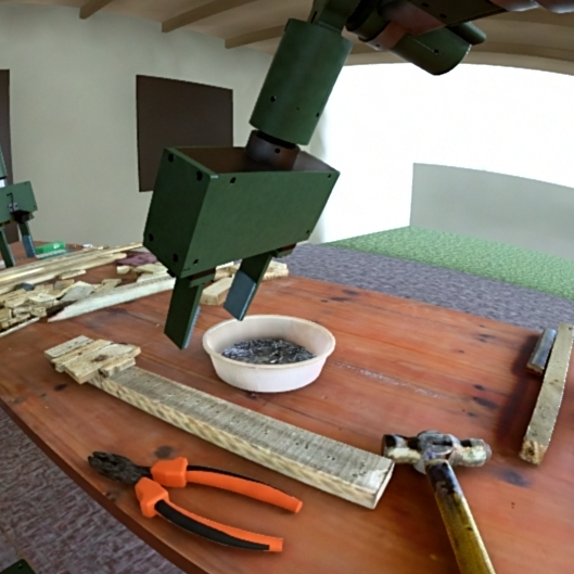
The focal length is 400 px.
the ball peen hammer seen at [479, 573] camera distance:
202mm.
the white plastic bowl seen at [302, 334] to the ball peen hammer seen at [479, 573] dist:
423mm.
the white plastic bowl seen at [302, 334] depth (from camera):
592mm.
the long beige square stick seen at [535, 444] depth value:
342mm.
